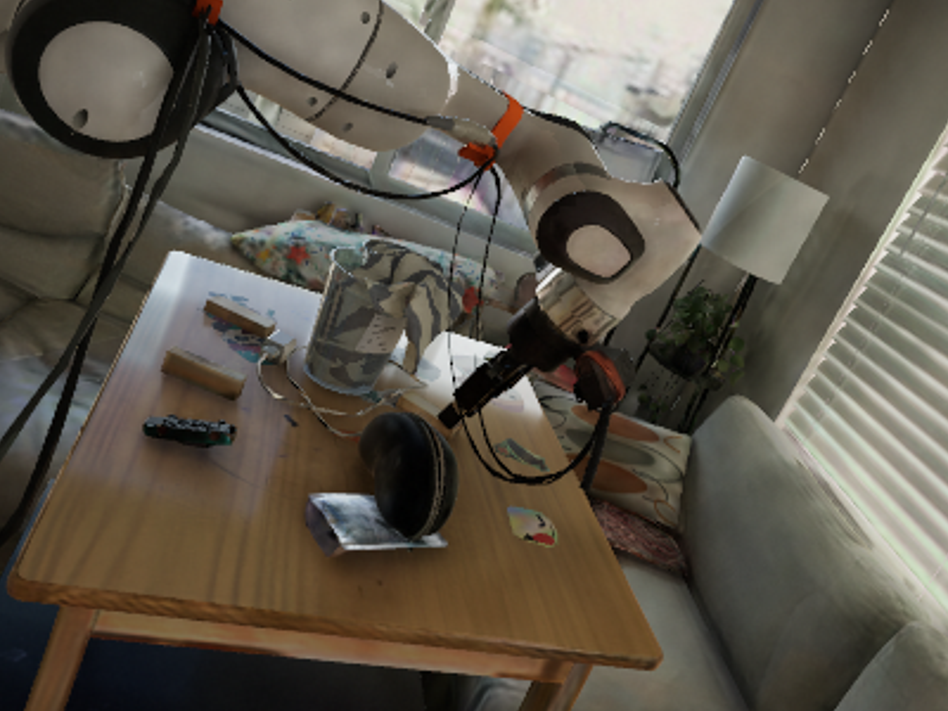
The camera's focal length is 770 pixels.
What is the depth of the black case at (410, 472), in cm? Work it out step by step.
Actual size ≈ 7.1 cm
Endpoints: (374, 485), (454, 457)
Size in pixels = √((454 - 374)² + (485 - 457)²) = 85 px
Distance from the camera = focal length · actual size / size in pixels = 770 · 7.1 / 85 = 64.3 cm
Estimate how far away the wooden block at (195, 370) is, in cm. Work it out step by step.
Actual size ≈ 7.7 cm
Endpoints: (164, 358), (241, 388)
Size in pixels = √((241 - 164)² + (388 - 358)²) = 83 px
Distance from the camera = focal length · actual size / size in pixels = 770 · 7.7 / 83 = 71.4 cm
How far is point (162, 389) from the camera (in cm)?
72.0
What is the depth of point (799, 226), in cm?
216.0
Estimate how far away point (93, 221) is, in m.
1.919
